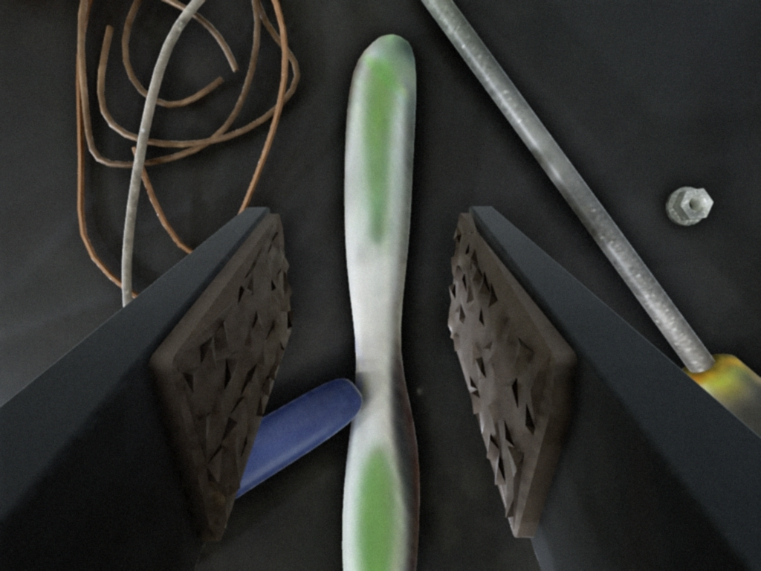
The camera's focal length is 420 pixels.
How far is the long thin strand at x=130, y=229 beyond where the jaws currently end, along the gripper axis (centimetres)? 1.8 cm
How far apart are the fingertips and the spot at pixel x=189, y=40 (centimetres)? 7.7 cm
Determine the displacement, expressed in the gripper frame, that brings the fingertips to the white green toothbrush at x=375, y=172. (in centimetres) right: 0.1 cm, up: 1.5 cm, forward: 2.3 cm
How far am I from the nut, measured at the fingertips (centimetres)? 8.3 cm
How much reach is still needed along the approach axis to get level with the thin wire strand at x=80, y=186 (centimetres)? 2.8 cm
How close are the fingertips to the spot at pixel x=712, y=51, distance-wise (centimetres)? 10.4 cm
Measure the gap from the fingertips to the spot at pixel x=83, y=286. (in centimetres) 7.4 cm
